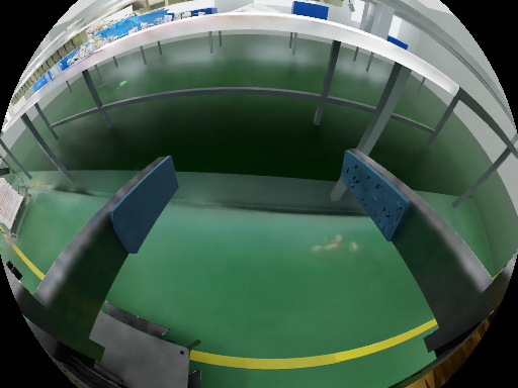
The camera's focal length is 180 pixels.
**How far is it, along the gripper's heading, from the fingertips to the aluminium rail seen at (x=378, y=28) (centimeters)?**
The aluminium rail seen at (x=378, y=28) is 27.7 centimeters ahead.

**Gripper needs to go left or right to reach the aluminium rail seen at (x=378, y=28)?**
It's right for the aluminium rail seen at (x=378, y=28).

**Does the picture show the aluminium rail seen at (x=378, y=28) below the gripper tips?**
No.

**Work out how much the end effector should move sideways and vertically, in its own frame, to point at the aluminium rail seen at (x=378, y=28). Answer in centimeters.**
To center the aluminium rail seen at (x=378, y=28) on the tool axis, the gripper moves 26.3 centimeters to the right and 23.2 centimeters up.

